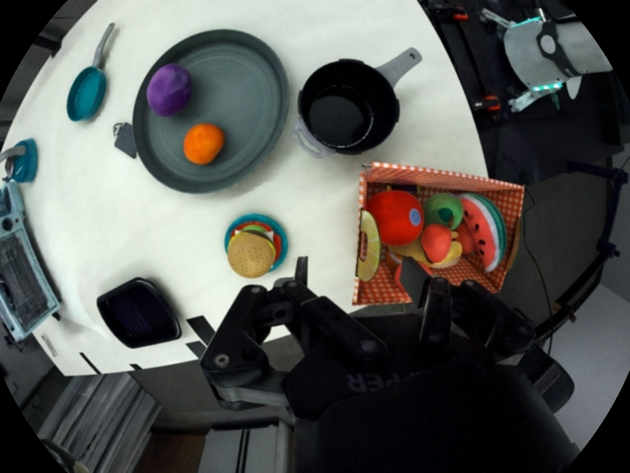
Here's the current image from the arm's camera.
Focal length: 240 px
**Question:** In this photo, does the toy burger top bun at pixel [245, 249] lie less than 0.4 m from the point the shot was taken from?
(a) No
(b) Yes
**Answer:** (b)

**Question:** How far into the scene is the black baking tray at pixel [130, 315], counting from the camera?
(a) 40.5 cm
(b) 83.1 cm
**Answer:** (a)

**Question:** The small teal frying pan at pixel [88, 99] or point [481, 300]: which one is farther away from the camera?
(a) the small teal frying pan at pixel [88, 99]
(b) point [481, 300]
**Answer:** (a)

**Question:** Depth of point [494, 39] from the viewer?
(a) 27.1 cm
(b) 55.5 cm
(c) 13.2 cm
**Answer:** (a)

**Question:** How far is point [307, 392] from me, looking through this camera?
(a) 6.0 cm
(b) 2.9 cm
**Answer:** (a)

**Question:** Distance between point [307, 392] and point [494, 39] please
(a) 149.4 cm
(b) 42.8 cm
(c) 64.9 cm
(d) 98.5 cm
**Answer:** (c)

